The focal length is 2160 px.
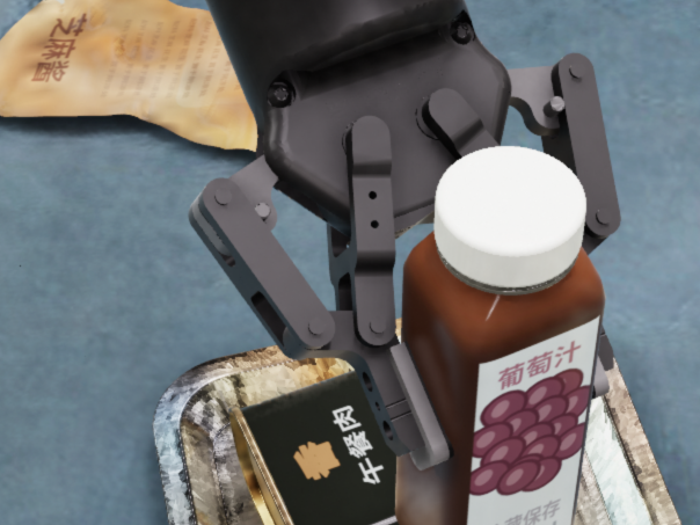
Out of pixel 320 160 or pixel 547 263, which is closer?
pixel 547 263

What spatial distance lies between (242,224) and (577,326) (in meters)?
0.104

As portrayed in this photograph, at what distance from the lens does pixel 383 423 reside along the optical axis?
65.4cm

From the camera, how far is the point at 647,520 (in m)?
0.822

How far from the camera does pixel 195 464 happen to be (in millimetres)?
873

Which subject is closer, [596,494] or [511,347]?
[511,347]

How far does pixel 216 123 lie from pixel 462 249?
0.451 m

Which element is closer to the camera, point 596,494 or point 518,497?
point 518,497

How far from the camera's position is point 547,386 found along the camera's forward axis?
63.6cm

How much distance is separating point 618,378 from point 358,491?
137 millimetres

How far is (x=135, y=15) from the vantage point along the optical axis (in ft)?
3.617

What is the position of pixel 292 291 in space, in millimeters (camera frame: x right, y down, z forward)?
(-17, 9, 641)

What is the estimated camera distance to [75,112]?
1048mm

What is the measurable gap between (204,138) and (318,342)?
0.402 meters

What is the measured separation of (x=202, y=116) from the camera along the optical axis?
1036 mm

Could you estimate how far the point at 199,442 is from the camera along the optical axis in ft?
2.913

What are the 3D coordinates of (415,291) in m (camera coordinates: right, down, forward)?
(0.019, 0.008, 0.626)
